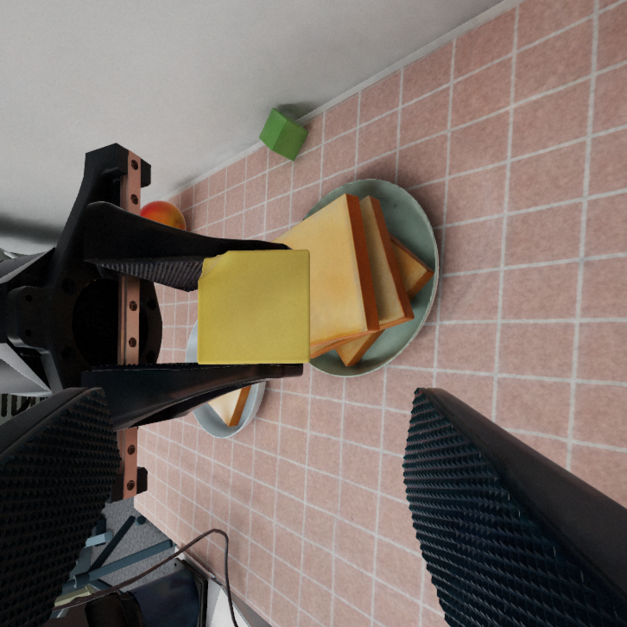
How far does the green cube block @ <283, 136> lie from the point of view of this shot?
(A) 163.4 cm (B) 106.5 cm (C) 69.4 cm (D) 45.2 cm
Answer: D
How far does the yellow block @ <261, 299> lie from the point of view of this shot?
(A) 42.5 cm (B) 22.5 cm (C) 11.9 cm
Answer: C
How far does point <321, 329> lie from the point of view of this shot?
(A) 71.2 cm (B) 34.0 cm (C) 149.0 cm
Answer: B
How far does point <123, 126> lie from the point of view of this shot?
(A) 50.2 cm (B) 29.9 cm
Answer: A
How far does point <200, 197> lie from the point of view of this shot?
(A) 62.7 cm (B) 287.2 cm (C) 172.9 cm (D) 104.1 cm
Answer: A
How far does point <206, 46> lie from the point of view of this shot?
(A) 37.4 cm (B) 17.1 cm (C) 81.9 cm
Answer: A
